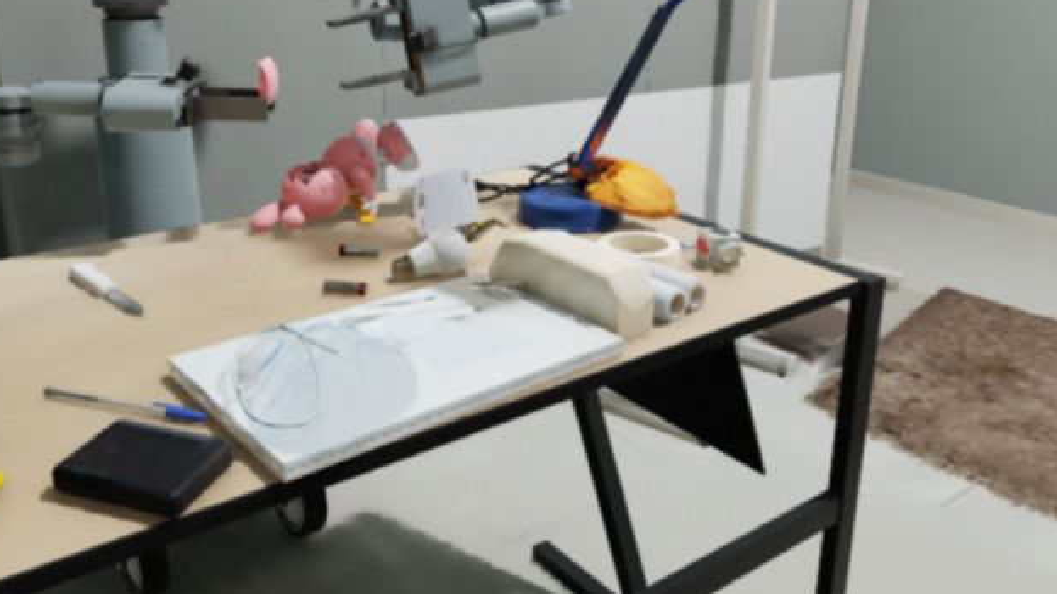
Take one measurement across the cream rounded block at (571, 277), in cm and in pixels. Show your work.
Actual size ≈ 8.0 cm
Edges: (560, 308), (585, 241)
Apparent size = √((585 - 560)² + (308 - 241)²) = 72 px
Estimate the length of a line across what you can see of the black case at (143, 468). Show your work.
Actual size ≈ 11.1 cm
Edges: (71, 454), (213, 482)
Apparent size = √((213 - 71)² + (482 - 454)²) = 145 px
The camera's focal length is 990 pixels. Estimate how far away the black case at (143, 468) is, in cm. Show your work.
Depth = focal length × actual size / apparent size = 990 × 11.1 / 145 = 75.8 cm
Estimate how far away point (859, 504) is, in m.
2.066
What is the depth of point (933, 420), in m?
2.386
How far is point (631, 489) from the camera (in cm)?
211.3
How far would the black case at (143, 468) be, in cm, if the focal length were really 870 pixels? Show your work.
Depth = focal length × actual size / apparent size = 870 × 11.1 / 145 = 66.6 cm
